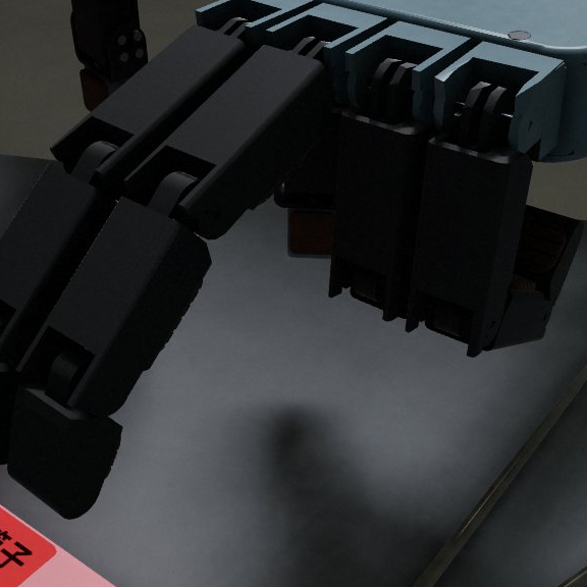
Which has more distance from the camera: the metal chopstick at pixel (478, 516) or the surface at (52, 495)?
The metal chopstick at pixel (478, 516)
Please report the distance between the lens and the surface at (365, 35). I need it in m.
0.212 metres
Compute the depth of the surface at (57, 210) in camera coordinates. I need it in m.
0.205 metres
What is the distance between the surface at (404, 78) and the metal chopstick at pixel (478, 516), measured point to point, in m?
0.197 metres
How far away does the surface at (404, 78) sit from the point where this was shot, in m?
0.199 metres
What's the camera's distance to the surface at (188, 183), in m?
0.195 metres
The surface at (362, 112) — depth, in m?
0.212 metres
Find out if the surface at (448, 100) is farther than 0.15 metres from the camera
Yes
